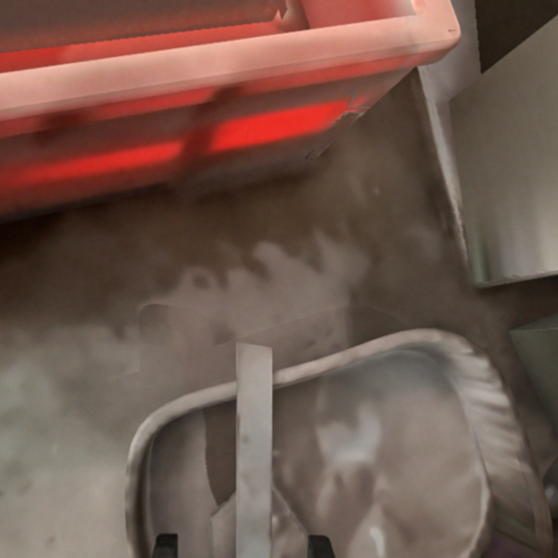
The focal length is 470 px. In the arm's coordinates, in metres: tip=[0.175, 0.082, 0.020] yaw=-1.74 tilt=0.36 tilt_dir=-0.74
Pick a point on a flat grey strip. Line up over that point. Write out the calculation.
Flat grey strip: at (257, 540)
Going straight down, the gripper lands at: (213, 508)
Offset right in the image ~ 0.015 m
Offset up in the image ~ -0.006 m
Image right, in the arm's axes = (cos(yaw), sin(yaw)) = (cos(-1.74), sin(-1.74)) = (-0.168, -0.986)
Image up, in the arm's axes = (-sin(yaw), cos(yaw)) = (0.986, -0.168)
Move = offset right * image right + offset up * image up = 0.015 * (-0.168, -0.986) + (-0.006) * (0.986, -0.168) = (-0.008, -0.014) m
Goal = tip + move = (0.175, 0.082) + (-0.008, -0.014) = (0.167, 0.068) m
Length of the move = sqrt((-0.008)**2 + (-0.014)**2) = 0.016 m
Lined up before the move (within 0.02 m)? 0.016 < 0.02, so yes
